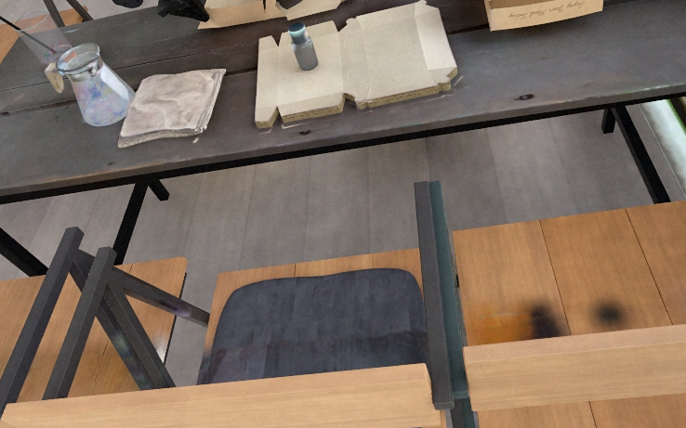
Guess how far the point at <528, 263> is from the lens.
Answer:
38.0 in
Which is farther from the spot the photo was taken from, the point at <594, 365> or the clear glass jug at <103, 110>?
Answer:
the clear glass jug at <103, 110>
How much farther from the viewer is the folded beige towel at <170, 98> than the point at <283, 380>?
Answer:
22.1 in
What's the spatial distance between the clear glass jug at <103, 110> and the folded beige towel at <170, 98>?
Answer:
5.0 in
